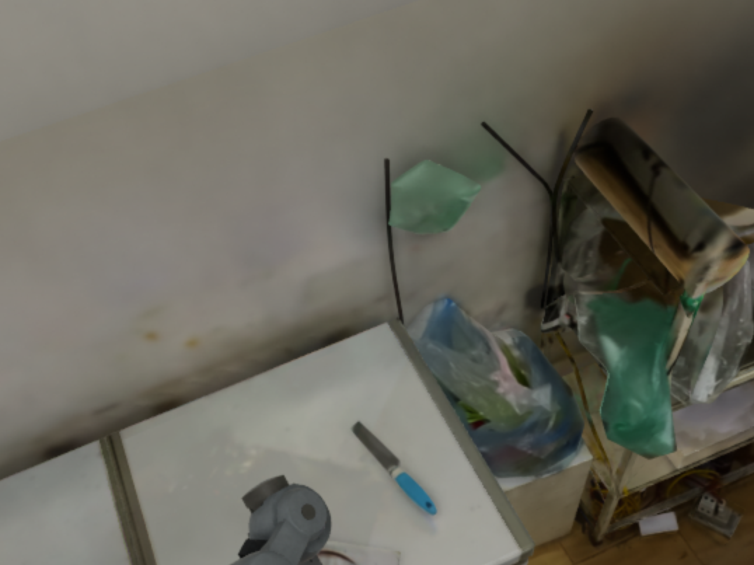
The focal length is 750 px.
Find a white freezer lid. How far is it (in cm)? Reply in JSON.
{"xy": [189, 544], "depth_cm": 126.3}
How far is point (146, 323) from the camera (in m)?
1.303
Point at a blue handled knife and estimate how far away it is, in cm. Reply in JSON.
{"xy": [405, 484], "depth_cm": 126.8}
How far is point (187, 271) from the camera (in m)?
1.249
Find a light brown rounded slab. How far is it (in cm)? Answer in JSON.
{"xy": [701, 248], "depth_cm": 109.7}
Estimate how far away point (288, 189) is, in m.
1.200
